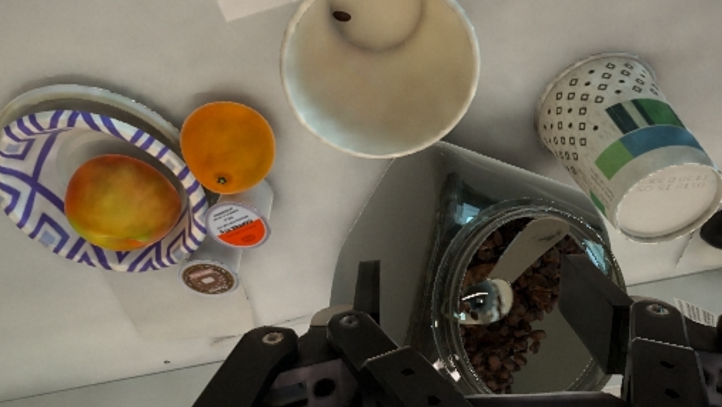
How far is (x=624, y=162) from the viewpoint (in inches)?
10.00

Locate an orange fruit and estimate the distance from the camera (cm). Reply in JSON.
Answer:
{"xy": [210, 152], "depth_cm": 30.5}

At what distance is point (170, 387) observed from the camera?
54.8 centimetres

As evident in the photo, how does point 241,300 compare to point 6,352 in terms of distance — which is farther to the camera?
point 6,352

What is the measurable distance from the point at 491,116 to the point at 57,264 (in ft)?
1.370

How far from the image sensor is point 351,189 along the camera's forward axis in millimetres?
392

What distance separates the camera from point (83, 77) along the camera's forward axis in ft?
1.093

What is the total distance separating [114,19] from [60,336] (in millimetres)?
382

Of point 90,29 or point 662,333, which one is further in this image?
point 90,29

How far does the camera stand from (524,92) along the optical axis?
33.4cm

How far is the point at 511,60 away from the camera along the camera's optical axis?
31.9 cm

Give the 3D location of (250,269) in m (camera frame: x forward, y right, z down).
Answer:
(0.455, -0.106, 0.063)

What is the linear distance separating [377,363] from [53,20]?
1.083 feet

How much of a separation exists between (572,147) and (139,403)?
534 mm

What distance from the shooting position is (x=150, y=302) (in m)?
0.484

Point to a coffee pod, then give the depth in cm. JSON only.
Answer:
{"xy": [226, 223], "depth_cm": 35.7}

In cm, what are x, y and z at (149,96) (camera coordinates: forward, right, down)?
(34.1, -15.1, -7.7)

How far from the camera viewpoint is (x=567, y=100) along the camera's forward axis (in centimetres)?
31.0

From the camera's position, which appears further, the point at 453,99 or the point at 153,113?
the point at 153,113
